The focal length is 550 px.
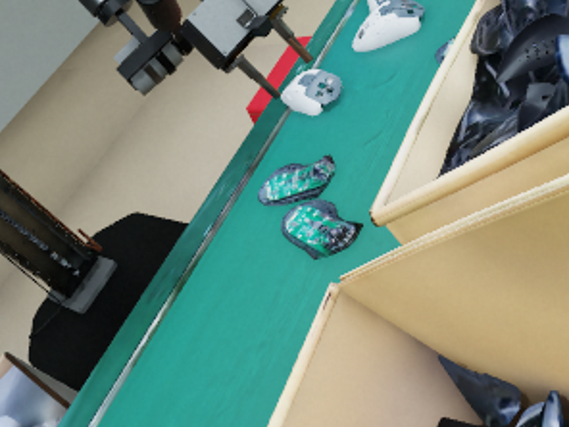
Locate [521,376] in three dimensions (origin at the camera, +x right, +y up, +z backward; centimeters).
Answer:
(16.8, -11.6, -41.1)

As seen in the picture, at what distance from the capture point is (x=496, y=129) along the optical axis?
0.490 meters

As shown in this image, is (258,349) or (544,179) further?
(258,349)

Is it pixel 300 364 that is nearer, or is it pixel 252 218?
pixel 300 364

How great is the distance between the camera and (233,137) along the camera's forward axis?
2.229 m

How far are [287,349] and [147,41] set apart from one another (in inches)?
27.88

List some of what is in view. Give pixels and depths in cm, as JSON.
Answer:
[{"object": "white mouse shell", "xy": [300, 91], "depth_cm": 83.5}]

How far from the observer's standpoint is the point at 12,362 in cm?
101.3

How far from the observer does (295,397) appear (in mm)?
406

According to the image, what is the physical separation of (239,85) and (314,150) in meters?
1.765

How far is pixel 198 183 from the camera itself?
2138 millimetres

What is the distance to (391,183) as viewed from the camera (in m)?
0.489

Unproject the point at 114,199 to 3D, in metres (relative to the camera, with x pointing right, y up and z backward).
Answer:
(-0.746, 0.063, -2.341)

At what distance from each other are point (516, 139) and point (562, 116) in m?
0.033

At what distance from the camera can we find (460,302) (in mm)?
356

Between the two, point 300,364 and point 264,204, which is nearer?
point 300,364

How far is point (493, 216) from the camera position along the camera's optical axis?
26.9 centimetres

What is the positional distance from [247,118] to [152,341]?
167.6cm
